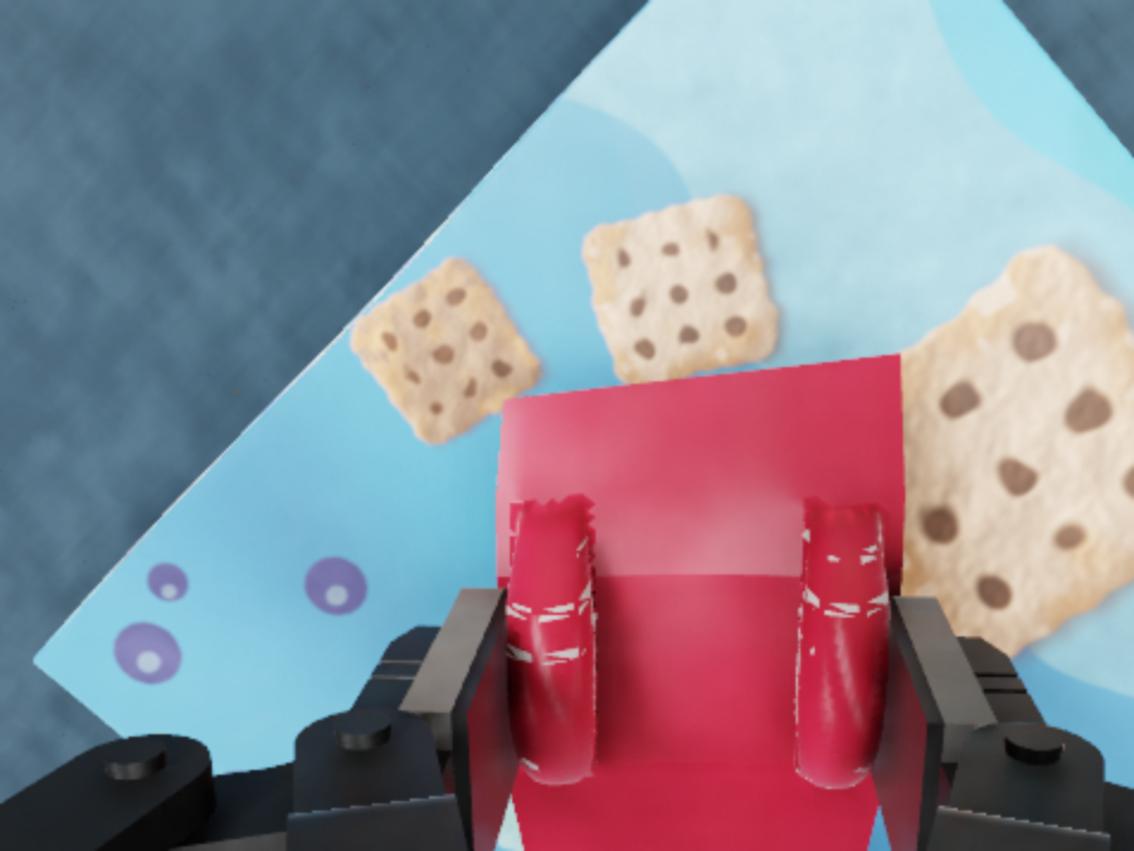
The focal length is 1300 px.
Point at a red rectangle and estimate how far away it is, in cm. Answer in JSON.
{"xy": [703, 663], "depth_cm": 15.9}
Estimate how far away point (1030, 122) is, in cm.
16.2
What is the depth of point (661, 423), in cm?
15.4
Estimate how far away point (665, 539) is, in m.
0.155
